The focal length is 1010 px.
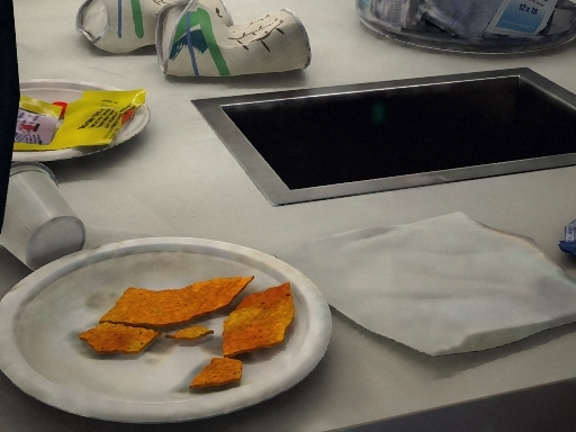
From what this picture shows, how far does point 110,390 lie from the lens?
43.0cm

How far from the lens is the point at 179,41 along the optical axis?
780mm

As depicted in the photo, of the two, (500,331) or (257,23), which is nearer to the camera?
(500,331)

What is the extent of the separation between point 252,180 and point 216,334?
177 millimetres

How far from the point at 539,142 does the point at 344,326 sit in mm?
387

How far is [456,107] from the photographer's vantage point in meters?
0.82

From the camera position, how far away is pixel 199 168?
647 mm

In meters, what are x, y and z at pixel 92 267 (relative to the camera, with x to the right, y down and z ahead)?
(-0.097, 0.025, 0.505)

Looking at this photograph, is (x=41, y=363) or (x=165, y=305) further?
(x=165, y=305)

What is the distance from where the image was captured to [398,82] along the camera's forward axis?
2.635 feet

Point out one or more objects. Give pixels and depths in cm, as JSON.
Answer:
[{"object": "yellow wrapper", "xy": [116, 108], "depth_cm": 67.3}, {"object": "white napkin", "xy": [376, 270], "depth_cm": 52.5}]

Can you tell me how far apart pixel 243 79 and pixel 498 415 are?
16.96 inches

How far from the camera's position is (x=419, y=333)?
18.51 inches

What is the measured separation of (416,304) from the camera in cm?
49.2

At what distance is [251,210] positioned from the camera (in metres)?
0.59

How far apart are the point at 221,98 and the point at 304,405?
1.237ft

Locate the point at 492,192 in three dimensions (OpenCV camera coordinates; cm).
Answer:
(12.6, -1.4, 62.4)

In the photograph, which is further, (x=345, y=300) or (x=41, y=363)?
(x=345, y=300)
